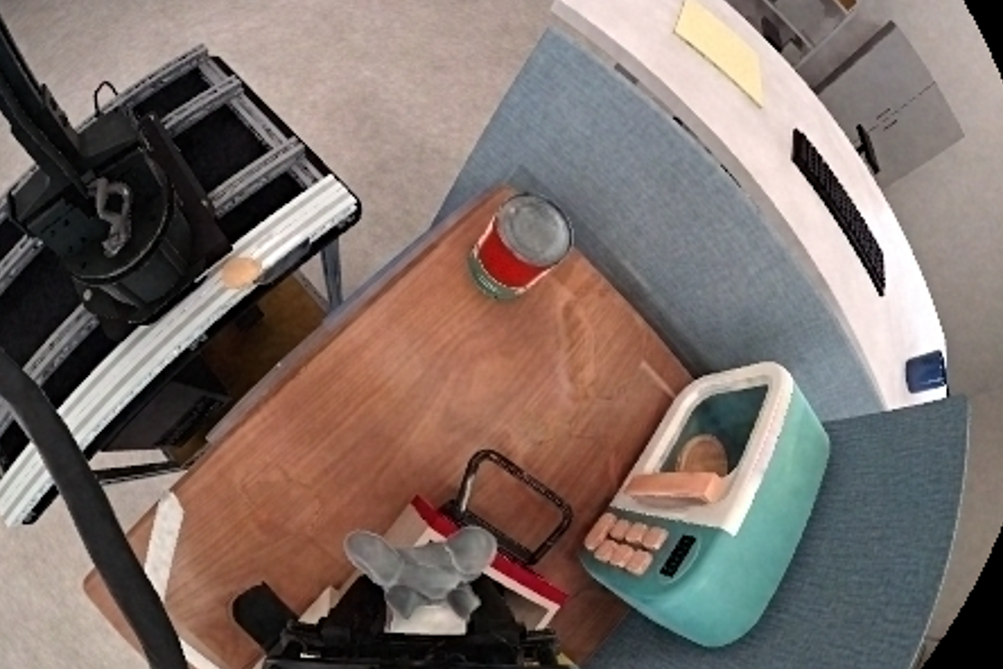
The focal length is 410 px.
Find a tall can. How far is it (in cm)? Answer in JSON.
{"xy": [504, 265], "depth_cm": 31.0}
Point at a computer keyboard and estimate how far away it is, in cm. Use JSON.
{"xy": [848, 218], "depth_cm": 49.1}
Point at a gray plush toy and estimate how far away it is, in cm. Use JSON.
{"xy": [419, 579], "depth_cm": 13.4}
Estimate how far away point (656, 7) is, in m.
0.553
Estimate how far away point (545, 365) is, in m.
0.358
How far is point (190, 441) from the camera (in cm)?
68.2
